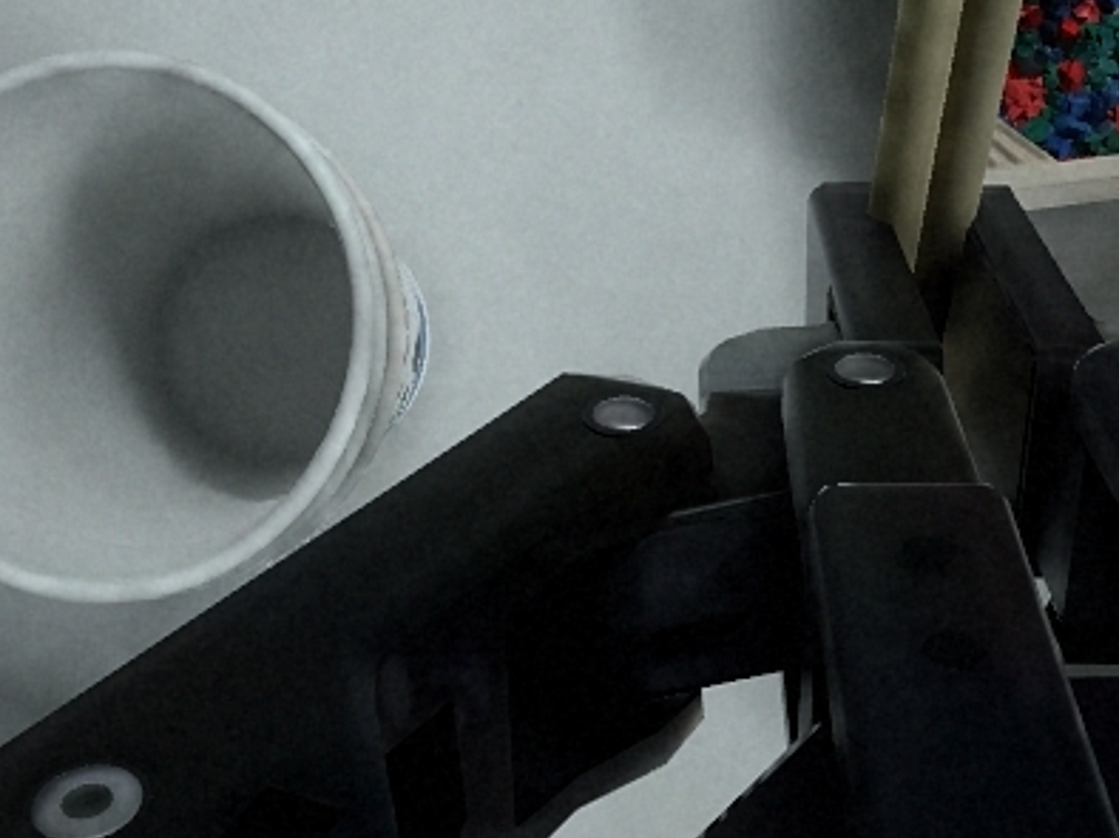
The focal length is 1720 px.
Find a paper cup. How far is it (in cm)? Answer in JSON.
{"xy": [120, 362], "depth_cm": 37.0}
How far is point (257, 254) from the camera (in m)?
0.385
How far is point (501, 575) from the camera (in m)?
0.106
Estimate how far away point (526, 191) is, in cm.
41.5
